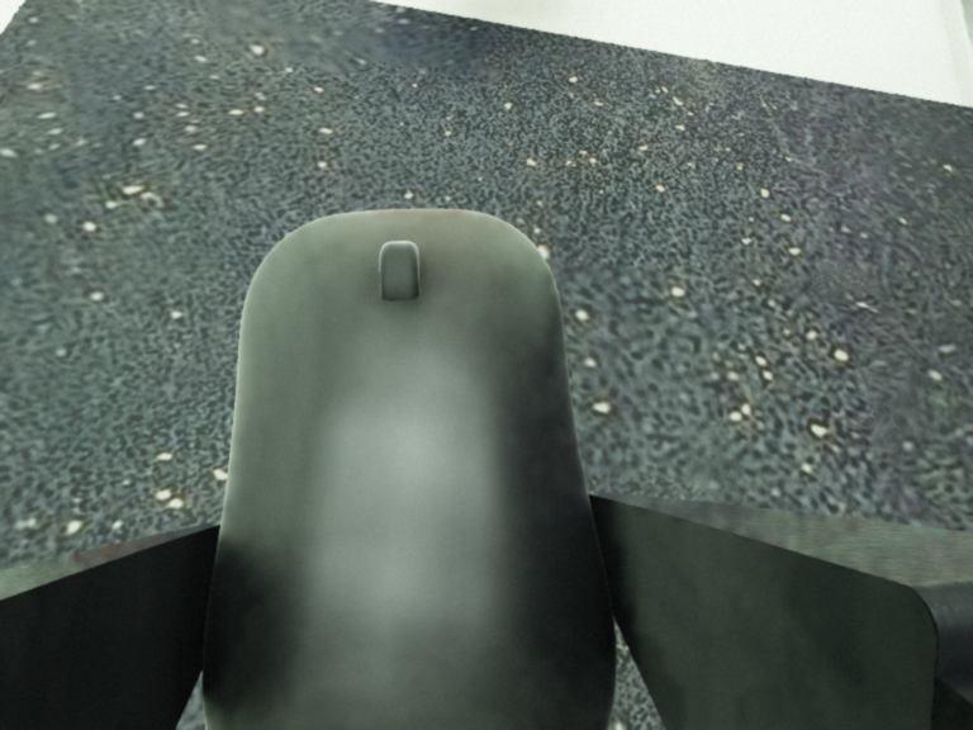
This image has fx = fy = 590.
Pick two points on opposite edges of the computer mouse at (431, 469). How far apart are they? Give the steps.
True size ≈ 5.7 cm
Edge pixels: (228, 469), (582, 469)
Size in the image = 582 - 228 = 354 px
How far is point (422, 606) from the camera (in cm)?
8.0
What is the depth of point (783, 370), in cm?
29.2
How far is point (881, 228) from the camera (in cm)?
33.2
